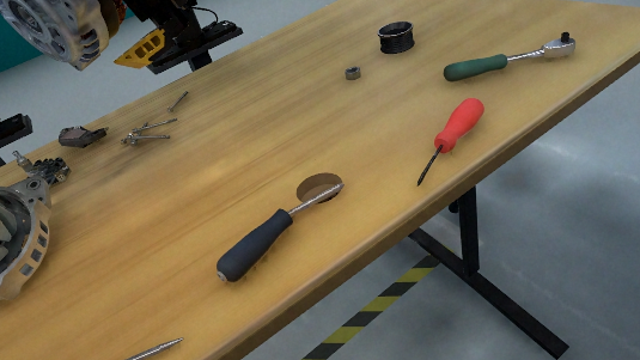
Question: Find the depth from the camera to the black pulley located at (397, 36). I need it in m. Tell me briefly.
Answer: Somewhere near 0.661 meters.

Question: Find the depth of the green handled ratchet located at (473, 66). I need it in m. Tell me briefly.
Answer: Somewhere near 0.550 meters.

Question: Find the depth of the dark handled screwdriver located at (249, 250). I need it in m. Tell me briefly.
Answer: Somewhere near 0.385 meters.

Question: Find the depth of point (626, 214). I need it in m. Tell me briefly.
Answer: Somewhere near 1.241 meters.

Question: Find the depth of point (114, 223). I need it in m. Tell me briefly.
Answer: Somewhere near 0.513 meters.

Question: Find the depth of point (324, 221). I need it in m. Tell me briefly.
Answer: Somewhere near 0.425 meters.

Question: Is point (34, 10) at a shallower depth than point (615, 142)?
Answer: yes

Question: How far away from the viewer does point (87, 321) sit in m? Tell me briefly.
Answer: That's 0.399 meters.

